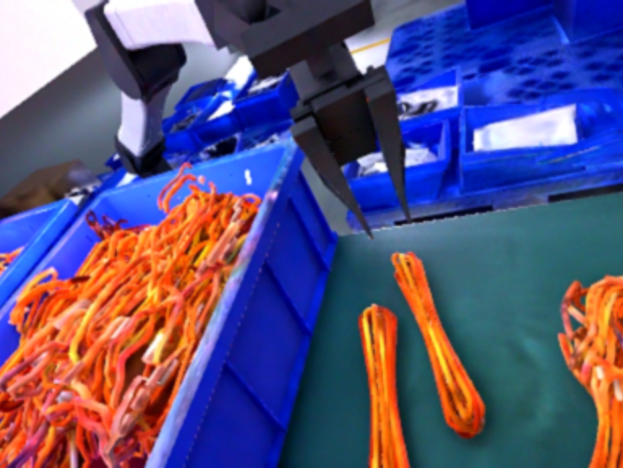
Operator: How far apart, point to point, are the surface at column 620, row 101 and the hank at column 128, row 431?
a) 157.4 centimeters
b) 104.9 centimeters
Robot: a
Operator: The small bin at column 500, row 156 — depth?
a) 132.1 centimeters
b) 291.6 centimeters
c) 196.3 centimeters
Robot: a
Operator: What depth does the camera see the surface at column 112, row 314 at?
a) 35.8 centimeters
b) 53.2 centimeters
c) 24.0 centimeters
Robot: a
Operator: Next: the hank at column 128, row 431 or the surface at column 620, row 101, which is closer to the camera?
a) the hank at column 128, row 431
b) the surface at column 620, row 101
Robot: a
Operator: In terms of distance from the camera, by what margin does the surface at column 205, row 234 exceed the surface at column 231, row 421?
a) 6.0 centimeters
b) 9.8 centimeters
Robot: b
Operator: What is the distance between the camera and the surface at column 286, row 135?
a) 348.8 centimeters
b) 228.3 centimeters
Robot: b
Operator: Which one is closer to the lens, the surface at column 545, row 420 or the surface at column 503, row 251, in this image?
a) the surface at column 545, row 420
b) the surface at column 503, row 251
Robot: a
